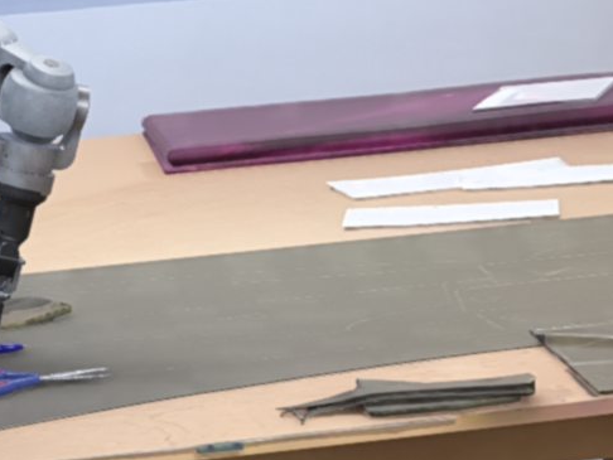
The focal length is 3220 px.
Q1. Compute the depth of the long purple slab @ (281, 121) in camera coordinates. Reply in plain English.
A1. Maybe 5.13 m.

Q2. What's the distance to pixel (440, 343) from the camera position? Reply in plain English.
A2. That's 3.83 m.

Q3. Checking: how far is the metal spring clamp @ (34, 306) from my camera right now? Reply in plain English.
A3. Depth: 4.06 m.

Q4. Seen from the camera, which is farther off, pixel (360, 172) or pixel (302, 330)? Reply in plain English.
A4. Pixel (360, 172) is the farther one.

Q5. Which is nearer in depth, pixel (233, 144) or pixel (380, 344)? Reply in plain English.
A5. Pixel (380, 344) is the nearer one.

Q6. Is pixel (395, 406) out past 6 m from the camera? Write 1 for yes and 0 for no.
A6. 0

